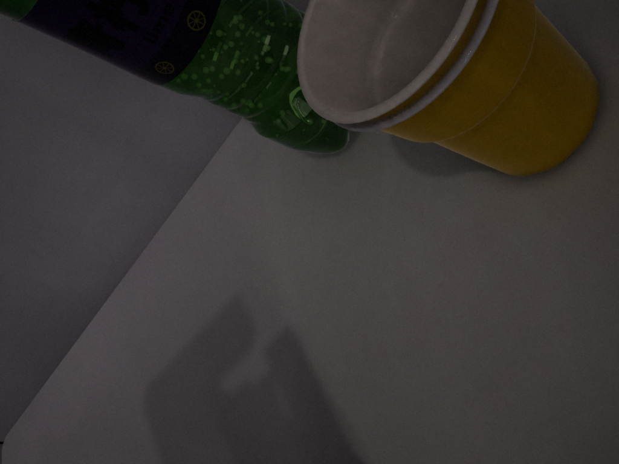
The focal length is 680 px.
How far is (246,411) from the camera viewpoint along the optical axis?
337 millimetres

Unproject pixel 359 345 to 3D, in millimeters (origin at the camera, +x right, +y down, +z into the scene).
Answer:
(21, 49, 292)

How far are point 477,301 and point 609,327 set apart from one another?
0.05 meters

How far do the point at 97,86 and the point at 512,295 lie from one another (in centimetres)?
25.1

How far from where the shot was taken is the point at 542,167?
242 millimetres

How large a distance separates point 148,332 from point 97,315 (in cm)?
8.1

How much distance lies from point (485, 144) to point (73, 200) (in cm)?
28.4

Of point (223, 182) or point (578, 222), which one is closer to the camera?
point (578, 222)

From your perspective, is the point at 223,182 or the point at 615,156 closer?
the point at 615,156

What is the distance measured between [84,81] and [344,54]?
19.0cm

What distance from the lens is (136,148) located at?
409 millimetres

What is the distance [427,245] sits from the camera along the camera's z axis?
10.97 inches

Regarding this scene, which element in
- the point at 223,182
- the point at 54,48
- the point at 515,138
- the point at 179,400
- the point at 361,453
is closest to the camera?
the point at 515,138

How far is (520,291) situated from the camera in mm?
241

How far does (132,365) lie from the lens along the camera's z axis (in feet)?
1.43

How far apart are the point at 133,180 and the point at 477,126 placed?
26.8 centimetres

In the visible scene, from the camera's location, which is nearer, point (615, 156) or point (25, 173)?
point (615, 156)

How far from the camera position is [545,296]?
0.23 metres

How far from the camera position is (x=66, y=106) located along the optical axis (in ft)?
1.23

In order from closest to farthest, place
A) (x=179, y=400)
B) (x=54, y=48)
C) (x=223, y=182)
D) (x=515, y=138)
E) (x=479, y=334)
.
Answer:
(x=515, y=138) < (x=479, y=334) < (x=54, y=48) < (x=179, y=400) < (x=223, y=182)

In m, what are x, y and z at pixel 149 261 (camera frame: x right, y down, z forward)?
(-0.107, 0.020, 0.455)

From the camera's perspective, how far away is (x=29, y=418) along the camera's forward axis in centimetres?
53.3

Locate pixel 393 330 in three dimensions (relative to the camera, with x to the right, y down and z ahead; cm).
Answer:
(3.5, 4.1, 28.0)
